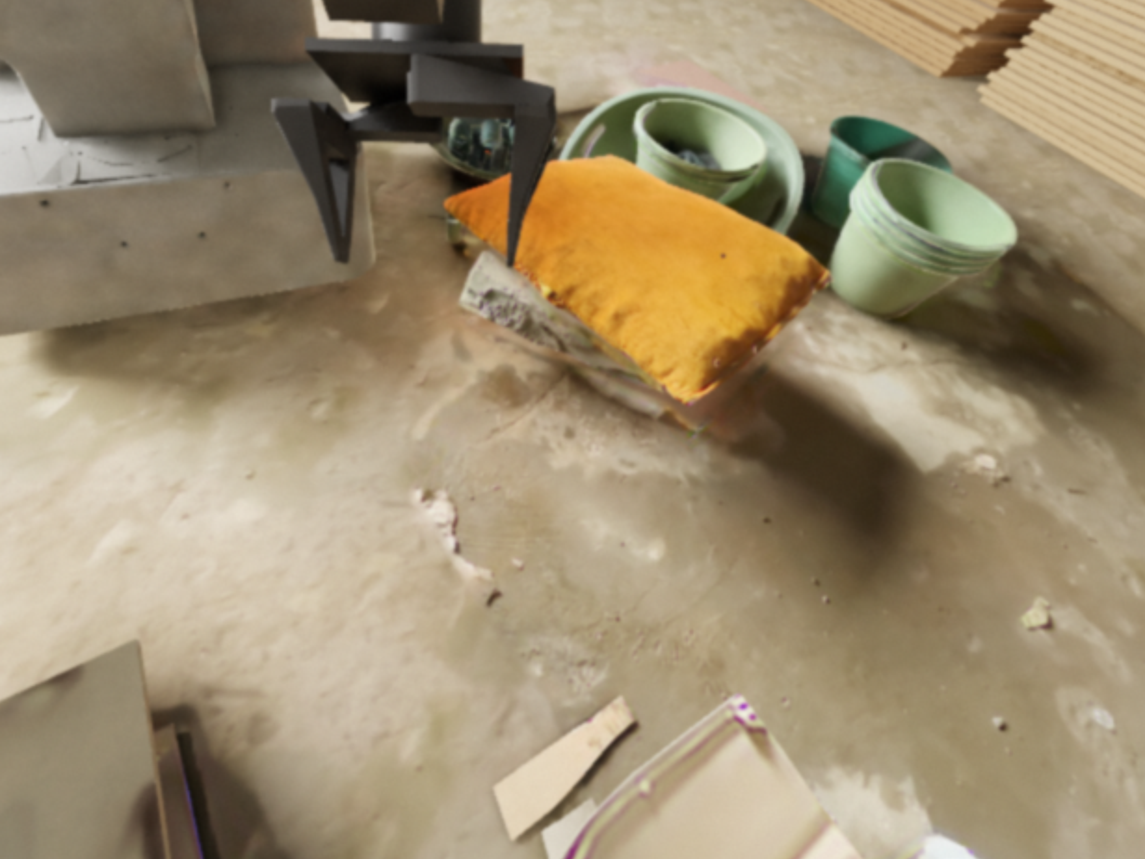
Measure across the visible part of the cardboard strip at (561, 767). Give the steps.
True size ≈ 15.0 cm
Endpoints: (502, 814), (630, 714)
Apparent size = √((630 − 502)² + (814 − 714)²) = 162 px
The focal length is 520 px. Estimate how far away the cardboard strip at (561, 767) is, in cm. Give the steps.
Depth = focal length × true size ÷ apparent size = 520 × 15.0 ÷ 162 = 48.1 cm
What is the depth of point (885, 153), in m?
1.186
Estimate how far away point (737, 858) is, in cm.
14.4
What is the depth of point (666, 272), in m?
0.614
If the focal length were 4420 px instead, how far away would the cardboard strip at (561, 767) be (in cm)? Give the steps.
Depth = focal length × true size ÷ apparent size = 4420 × 15.0 ÷ 162 = 409.3 cm
